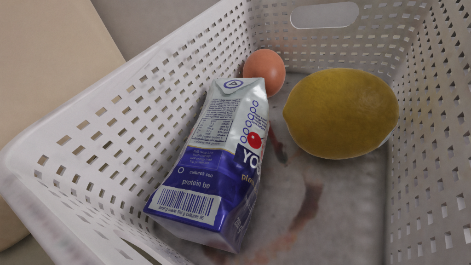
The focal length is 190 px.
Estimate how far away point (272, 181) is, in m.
0.129
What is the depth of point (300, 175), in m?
0.127
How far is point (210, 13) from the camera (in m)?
0.142
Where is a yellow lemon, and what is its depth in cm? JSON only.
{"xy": [324, 129], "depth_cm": 9.8}
